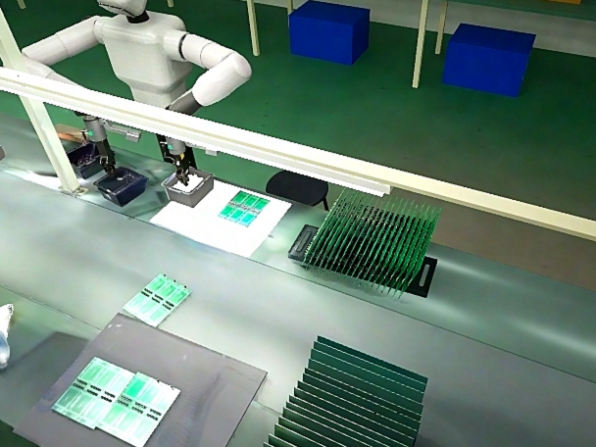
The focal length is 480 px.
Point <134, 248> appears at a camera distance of 1.7m.
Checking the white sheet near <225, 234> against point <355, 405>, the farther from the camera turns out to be the white sheet near <225, 234>.
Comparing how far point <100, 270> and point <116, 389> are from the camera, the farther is point <100, 270>.
